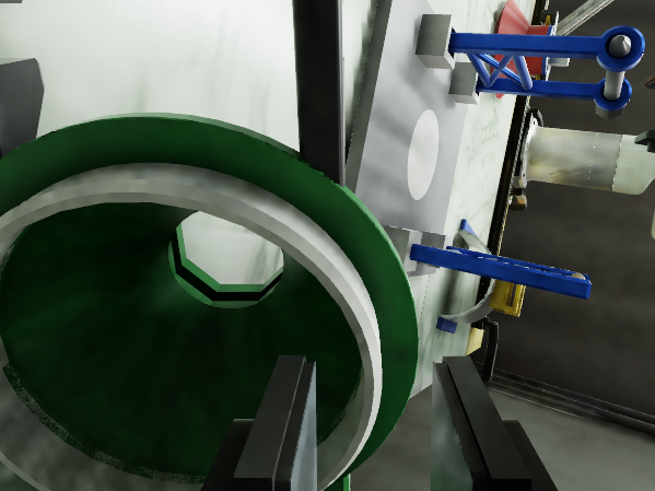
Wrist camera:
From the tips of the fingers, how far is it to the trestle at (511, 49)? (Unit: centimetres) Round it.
31
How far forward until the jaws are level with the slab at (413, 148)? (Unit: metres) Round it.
0.31
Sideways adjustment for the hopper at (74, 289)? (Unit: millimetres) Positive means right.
-86
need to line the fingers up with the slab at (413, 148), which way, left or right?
right
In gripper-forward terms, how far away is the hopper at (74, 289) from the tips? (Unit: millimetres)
46
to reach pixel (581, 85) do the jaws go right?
Yes
